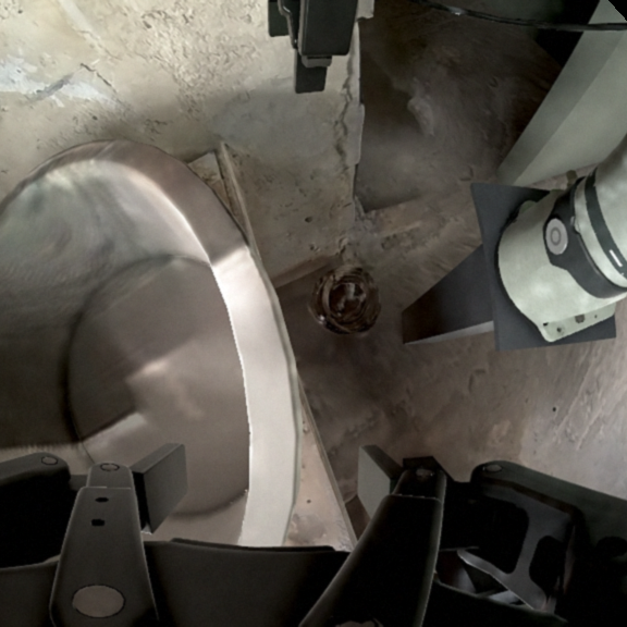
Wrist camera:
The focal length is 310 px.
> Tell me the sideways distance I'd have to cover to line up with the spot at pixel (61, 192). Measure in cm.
left: 22.9cm
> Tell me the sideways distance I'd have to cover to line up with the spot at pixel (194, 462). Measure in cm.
left: 11.6cm
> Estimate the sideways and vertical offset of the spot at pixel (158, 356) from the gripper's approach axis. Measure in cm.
left: 16.8cm; up: 4.4cm
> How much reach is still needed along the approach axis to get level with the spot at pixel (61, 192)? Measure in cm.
9.9cm
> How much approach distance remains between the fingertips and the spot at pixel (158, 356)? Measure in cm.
26.8cm
